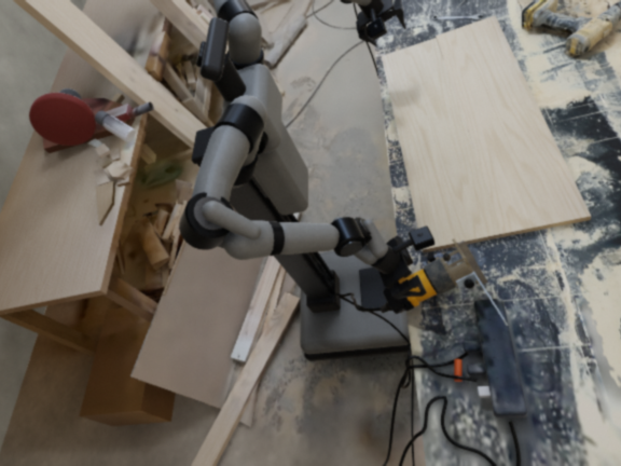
Quick one: how much further out is the spot at pixel x=113, y=150 than the dark power strip at x=500, y=346? -> ~3.3 ft
Quick one: how much further out is the spot at pixel x=401, y=342 than the pale board at x=461, y=216? -> ~2.1 ft
Quick one: how much further out is the spot at pixel x=367, y=179 than the spot at pixel x=212, y=441? -> ~1.7 ft
Quick one: how much further out is the spot at pixel x=35, y=191 than the spot at pixel x=440, y=205? -> ~2.7 ft
Can you estimate how far the dark power strip at x=500, y=346 is from the pale board at x=461, y=216? -> ~1.1 ft
